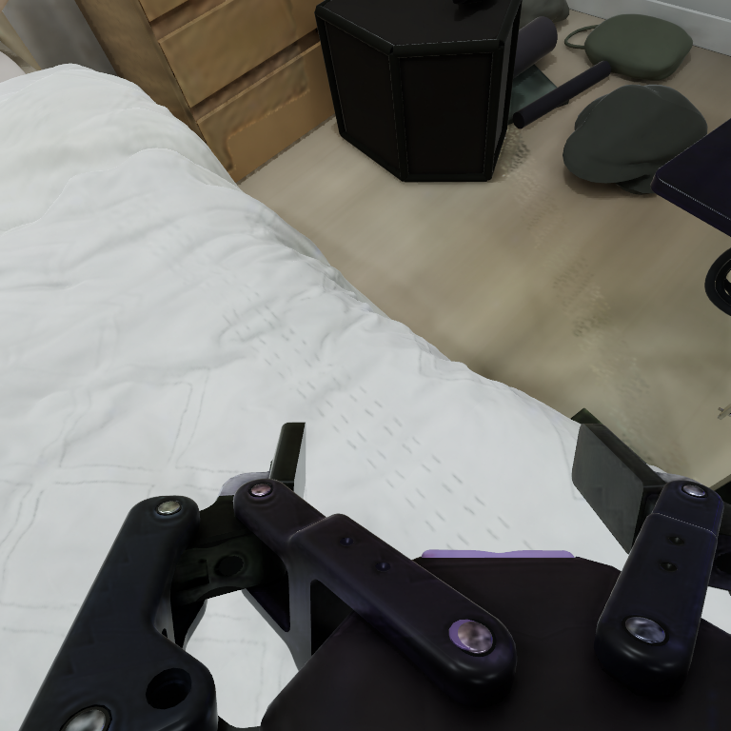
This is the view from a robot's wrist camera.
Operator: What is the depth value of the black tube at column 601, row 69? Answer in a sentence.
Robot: The distance between the lens and the black tube at column 601, row 69 is 66.5 in.
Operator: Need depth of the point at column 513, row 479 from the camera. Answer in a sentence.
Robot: The depth of the point at column 513, row 479 is 15.9 in.
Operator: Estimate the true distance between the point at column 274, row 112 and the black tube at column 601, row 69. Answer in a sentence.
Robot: distance from the point at column 274, row 112 to the black tube at column 601, row 69 is roughly 44.1 in
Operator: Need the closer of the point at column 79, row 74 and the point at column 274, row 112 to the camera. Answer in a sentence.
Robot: Depth-wise, of the point at column 79, row 74 and the point at column 274, row 112, the nearer is the point at column 79, row 74.
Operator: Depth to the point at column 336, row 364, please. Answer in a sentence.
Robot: The distance between the camera and the point at column 336, row 364 comes out to 19.0 in.
